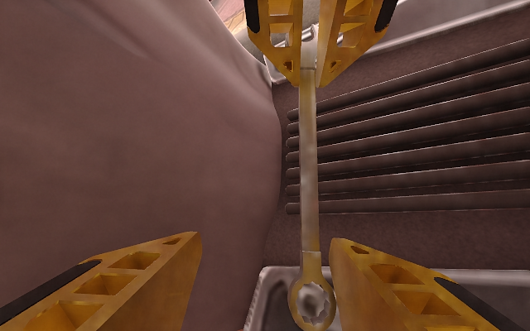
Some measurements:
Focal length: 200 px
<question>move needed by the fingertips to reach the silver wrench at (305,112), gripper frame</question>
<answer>Right by 2.1 centimetres, up by 4.8 centimetres, forward by 5.1 centimetres</answer>
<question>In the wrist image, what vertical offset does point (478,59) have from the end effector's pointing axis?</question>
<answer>Up by 7.7 centimetres</answer>
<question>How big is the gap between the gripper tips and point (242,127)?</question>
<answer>About 16.1 centimetres</answer>
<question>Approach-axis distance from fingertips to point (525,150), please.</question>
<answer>About 7.4 centimetres</answer>
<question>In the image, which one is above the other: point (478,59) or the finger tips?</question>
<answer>Point (478,59)</answer>
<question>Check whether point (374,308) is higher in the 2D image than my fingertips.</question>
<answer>No</answer>
